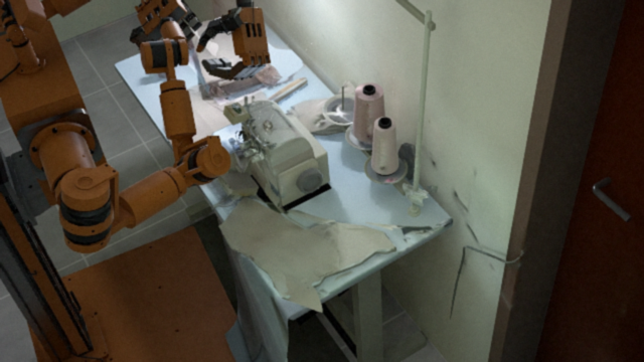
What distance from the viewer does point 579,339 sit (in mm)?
2302

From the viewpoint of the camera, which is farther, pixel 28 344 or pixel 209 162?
pixel 28 344

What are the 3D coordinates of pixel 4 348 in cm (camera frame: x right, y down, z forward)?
(-114.8, 60.6, 299.2)

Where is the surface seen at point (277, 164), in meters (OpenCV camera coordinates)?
(-0.121, -0.045, 2.241)

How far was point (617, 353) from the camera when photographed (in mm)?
2165

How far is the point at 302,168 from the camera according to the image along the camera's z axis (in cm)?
227.9

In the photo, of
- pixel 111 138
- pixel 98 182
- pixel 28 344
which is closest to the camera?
pixel 98 182

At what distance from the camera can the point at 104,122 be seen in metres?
3.753

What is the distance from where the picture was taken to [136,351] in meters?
2.579

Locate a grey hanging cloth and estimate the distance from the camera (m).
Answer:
[250, 281], 2.256 m

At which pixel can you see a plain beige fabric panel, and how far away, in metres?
(267,227), 2.291 metres

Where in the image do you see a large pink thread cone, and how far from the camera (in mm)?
[363, 106], 2243 mm

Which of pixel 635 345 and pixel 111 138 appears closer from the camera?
pixel 635 345

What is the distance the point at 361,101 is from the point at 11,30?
912mm

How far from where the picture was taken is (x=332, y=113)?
2445mm

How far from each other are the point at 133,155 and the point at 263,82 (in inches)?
44.76

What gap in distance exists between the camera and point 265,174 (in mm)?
2325

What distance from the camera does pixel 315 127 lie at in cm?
251.8

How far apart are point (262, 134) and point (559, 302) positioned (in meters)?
0.951

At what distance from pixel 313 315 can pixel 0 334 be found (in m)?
1.155
